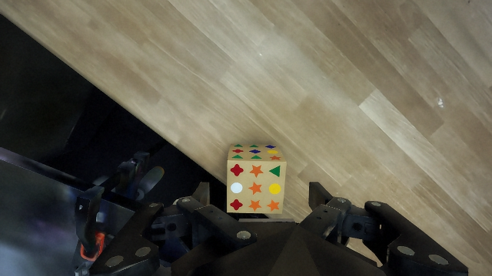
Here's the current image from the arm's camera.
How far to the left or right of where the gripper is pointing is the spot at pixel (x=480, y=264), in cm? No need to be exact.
32 cm right
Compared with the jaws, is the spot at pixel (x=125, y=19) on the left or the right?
left
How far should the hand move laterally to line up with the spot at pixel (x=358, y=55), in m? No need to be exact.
0.11 m right
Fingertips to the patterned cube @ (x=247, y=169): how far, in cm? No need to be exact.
around 2 cm
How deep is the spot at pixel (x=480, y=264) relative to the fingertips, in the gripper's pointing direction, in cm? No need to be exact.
around 8 cm
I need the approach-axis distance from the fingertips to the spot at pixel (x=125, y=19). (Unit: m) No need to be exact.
around 0.04 m
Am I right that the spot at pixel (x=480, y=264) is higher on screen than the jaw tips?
no
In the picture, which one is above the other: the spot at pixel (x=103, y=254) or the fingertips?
the fingertips
